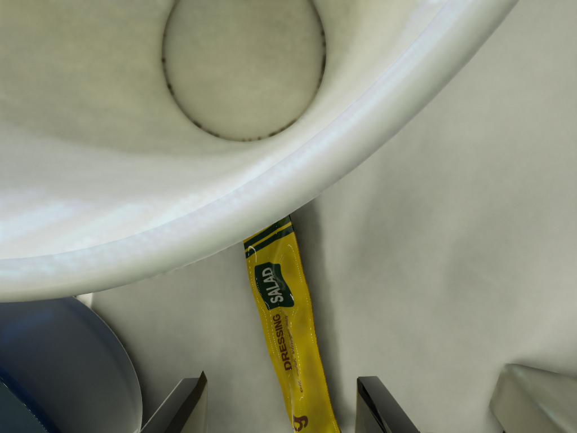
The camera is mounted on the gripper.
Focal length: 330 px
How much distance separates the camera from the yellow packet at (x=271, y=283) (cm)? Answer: ~14 cm
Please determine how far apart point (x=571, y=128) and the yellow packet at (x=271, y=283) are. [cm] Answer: ~13 cm
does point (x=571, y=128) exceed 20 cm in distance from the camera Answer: Nope
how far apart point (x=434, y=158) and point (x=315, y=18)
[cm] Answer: ~7 cm
